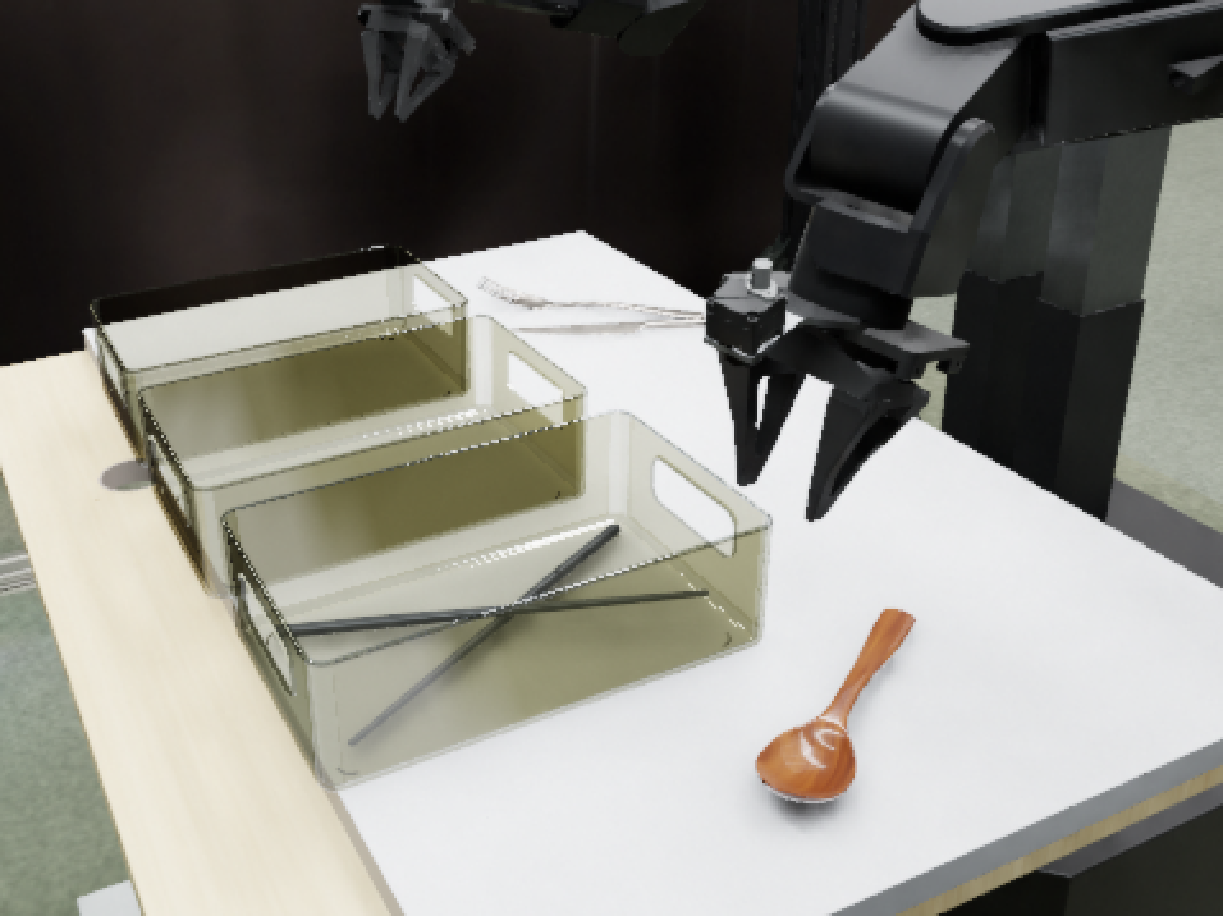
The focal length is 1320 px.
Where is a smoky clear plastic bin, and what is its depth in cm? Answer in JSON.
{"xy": [349, 712], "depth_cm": 60.2}
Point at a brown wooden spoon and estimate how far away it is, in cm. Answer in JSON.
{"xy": [789, 771], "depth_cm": 61.4}
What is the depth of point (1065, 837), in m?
0.608
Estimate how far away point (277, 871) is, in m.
0.604
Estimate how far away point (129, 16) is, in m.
2.062
